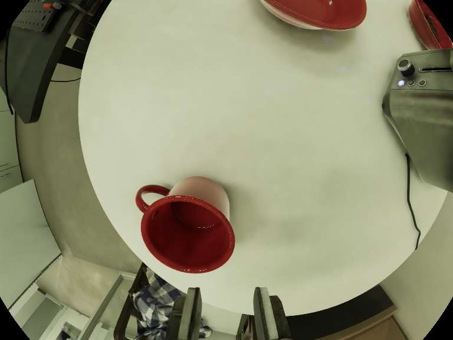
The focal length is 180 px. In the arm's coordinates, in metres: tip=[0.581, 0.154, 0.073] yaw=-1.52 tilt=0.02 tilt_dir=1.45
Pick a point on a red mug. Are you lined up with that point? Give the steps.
Red mug: pixel (173, 232)
Where the gripper would land: (228, 238)
Offset right in the picture ≈ -0.070 m
Offset up in the picture ≈ -0.029 m (measured in the arm's xy plane; from this camera angle, the point appears above the landing spot)
Picture right, in the arm's axes = (cos(yaw), sin(yaw)) = (cos(-1.52), sin(-1.52)) = (0.051, -0.999)
Picture up, in the arm's axes = (-sin(yaw), cos(yaw)) = (0.999, 0.051)
Move = offset right × picture right + offset up × picture up = -0.070 × (0.051, -0.999) + (-0.029) × (0.999, 0.051) = (-0.033, 0.068) m
Goal = tip + move = (0.581, 0.154) + (-0.033, 0.068) = (0.548, 0.222) m
Length of the move = √((-0.033)² + 0.068²) = 0.076 m
Lined up (within 0.02 m)? 0.076 ≥ 0.02, so no
